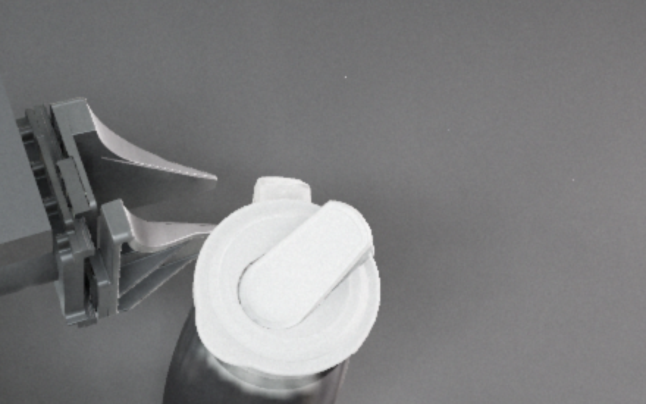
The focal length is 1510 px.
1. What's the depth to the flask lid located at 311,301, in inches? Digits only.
27.1
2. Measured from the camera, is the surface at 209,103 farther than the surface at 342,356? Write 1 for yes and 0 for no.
1
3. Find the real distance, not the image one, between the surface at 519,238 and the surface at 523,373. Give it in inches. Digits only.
3.6
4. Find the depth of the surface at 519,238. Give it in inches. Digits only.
38.8
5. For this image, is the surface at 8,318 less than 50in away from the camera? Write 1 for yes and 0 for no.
1
